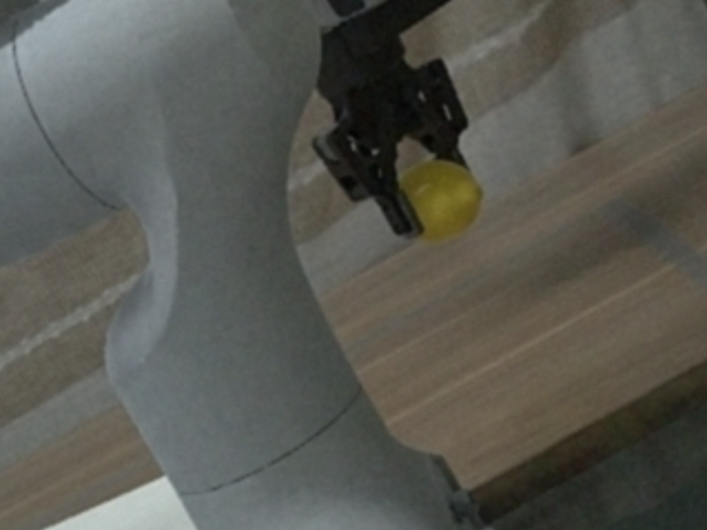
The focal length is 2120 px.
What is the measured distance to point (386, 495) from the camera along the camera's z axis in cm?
105.1

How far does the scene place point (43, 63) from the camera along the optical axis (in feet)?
3.310

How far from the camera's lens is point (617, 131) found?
2033 mm

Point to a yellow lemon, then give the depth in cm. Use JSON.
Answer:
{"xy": [455, 211], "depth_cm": 158.6}

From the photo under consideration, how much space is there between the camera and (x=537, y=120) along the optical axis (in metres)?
2.031

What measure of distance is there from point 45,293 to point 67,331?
4.2cm

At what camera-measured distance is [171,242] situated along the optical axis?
3.337 ft

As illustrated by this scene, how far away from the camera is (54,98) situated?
1.005 meters

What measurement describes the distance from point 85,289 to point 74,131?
1022mm

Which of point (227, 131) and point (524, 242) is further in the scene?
point (524, 242)

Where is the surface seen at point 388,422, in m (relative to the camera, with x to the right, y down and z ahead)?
(0.026, 0.113, 1.526)

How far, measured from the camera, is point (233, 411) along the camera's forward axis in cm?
104.0

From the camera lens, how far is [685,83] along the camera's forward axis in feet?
6.642

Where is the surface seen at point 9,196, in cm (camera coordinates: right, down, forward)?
(-16.5, -3.3, 102.6)

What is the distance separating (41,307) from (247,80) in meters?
1.058

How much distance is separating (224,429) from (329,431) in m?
0.052
